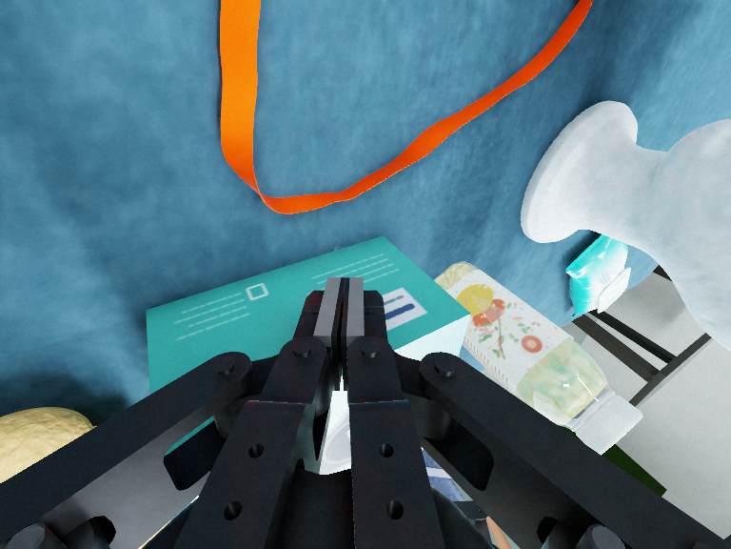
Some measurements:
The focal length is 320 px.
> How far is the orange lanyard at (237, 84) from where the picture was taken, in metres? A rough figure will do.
about 0.14 m
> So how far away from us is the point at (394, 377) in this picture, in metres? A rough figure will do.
about 0.07 m
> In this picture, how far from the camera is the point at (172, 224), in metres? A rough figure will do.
about 0.17 m
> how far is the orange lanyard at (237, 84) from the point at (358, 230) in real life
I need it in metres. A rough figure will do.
about 0.12 m
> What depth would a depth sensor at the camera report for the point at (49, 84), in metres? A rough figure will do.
about 0.12 m
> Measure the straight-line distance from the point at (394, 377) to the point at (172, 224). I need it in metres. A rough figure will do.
about 0.15 m
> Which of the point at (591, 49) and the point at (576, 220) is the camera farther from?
the point at (576, 220)
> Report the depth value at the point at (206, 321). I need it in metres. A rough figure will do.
about 0.18 m
